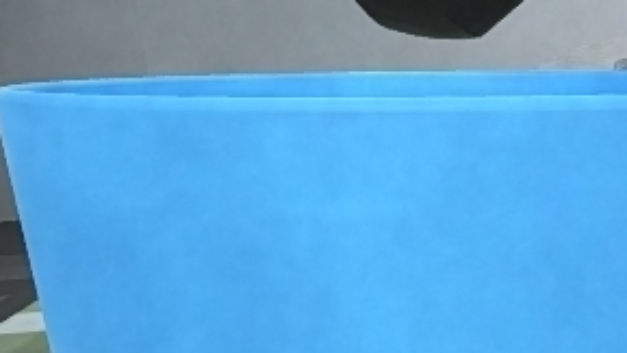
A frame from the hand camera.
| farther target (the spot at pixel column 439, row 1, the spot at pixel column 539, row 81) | the spot at pixel column 439, row 1 |
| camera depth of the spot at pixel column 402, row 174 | 3.3 cm |
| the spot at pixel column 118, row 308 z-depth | 4.3 cm |
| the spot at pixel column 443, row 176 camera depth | 3.2 cm |
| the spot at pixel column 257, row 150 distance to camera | 3.5 cm |
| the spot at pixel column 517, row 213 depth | 3.2 cm |
